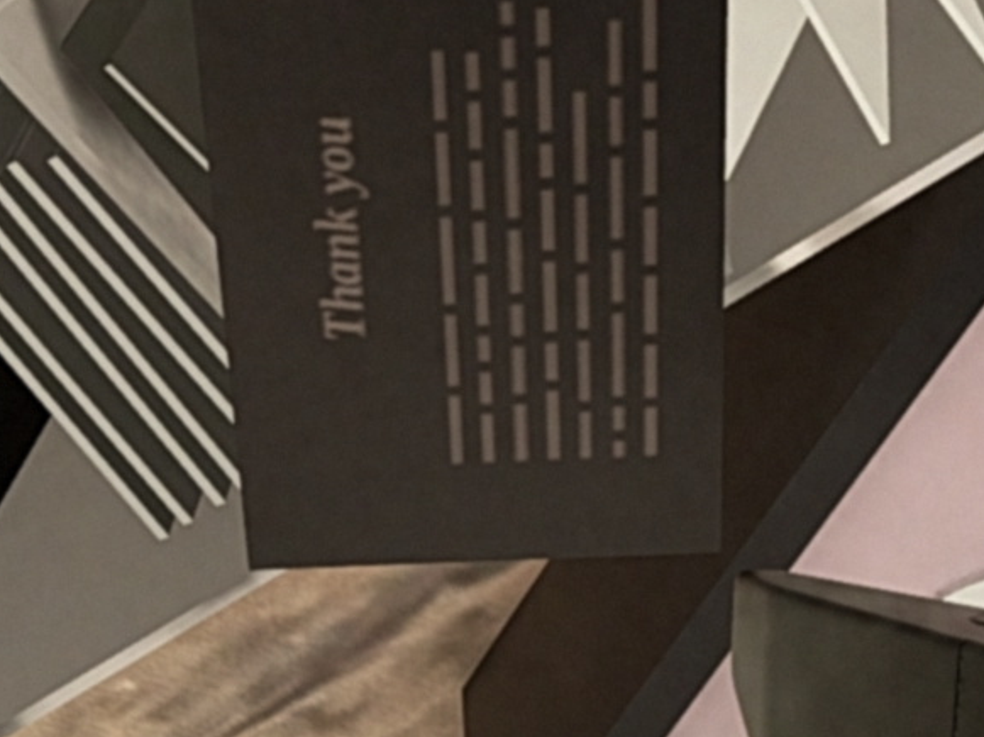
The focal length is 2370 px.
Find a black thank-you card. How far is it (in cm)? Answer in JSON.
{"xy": [432, 300], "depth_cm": 25.6}
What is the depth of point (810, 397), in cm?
32.0
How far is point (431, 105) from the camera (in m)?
0.24
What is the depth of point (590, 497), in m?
0.27
